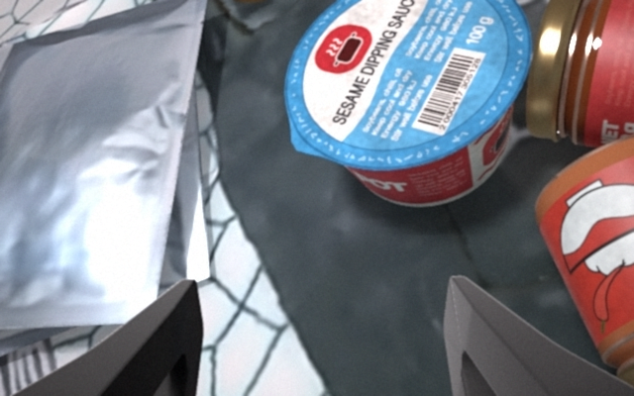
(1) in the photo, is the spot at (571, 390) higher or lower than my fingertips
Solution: Lower
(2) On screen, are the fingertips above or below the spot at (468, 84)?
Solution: Below
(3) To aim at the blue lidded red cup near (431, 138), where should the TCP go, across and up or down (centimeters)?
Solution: right 3, up 0
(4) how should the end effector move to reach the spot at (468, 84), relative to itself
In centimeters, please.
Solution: right 4, up 2, forward 8
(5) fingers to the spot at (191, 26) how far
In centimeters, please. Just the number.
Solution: 20
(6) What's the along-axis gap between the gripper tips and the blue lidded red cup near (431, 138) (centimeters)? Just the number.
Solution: 7
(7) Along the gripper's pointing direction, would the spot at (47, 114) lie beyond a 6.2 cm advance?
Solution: Yes
